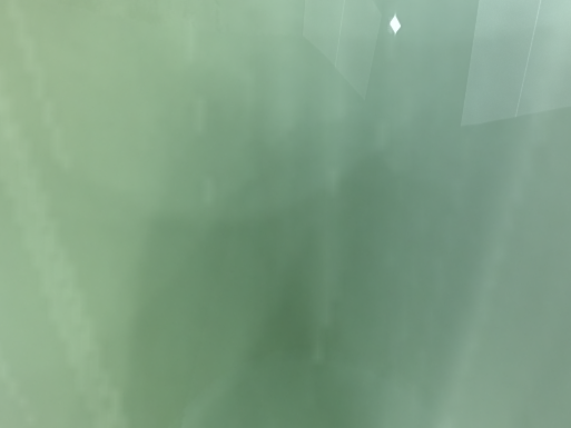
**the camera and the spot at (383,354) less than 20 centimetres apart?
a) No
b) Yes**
b

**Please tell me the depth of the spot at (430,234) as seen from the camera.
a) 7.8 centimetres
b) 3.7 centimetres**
a

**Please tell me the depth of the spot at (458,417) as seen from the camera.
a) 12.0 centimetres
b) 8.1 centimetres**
b

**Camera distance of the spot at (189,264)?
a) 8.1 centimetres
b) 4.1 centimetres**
a

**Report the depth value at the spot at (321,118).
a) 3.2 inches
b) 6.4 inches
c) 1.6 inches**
a

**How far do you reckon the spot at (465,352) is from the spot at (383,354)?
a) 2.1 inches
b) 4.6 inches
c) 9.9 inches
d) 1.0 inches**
d

